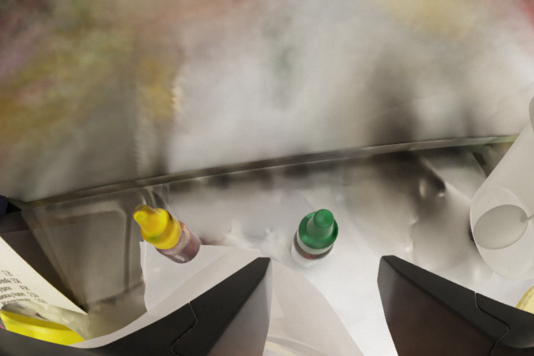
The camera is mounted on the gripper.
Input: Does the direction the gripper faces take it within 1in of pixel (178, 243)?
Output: No.
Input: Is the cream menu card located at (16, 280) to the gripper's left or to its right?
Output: Left.
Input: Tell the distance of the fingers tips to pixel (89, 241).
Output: Approx. 20.3cm.
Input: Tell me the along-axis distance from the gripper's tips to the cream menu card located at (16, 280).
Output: Approx. 2.4cm.
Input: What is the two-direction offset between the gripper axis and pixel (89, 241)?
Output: 18.2cm to the left; 3.7cm down.
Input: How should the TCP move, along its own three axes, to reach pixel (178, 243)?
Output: 7.8cm to the left; 1.8cm down; 5.6cm forward.
